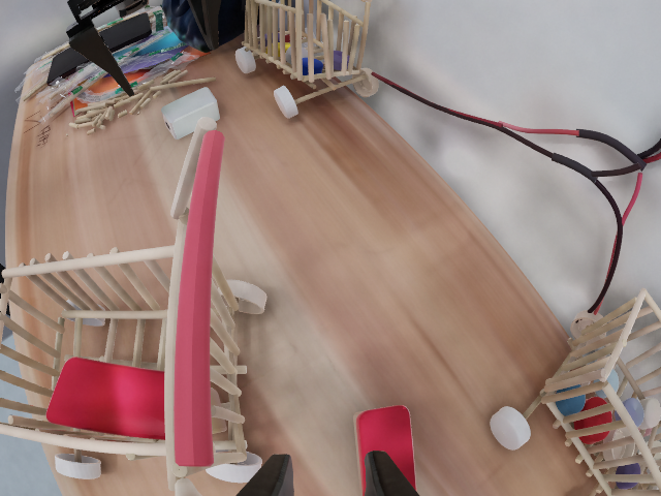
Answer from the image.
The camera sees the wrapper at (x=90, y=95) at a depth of 29.9cm.
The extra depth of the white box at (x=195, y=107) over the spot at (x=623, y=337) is 14.2cm.
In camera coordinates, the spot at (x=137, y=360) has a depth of 16.1cm.
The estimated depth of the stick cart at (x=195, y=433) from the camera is 3.3cm.
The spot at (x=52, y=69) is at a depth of 31.9cm.
